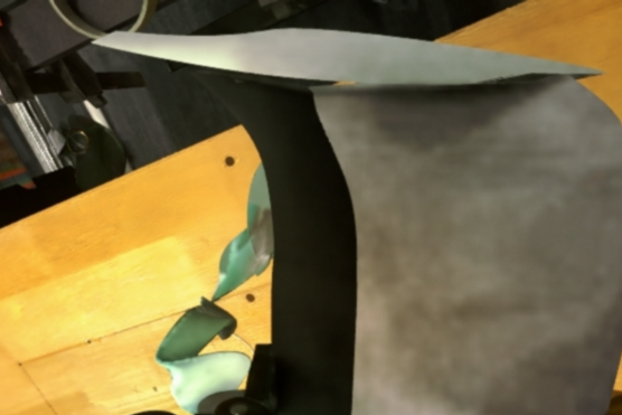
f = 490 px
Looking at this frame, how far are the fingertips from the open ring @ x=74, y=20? 0.394 meters
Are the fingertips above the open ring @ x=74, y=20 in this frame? no
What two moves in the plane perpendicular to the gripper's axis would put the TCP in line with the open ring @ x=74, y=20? left by 0.213 meters, up by 0.167 meters
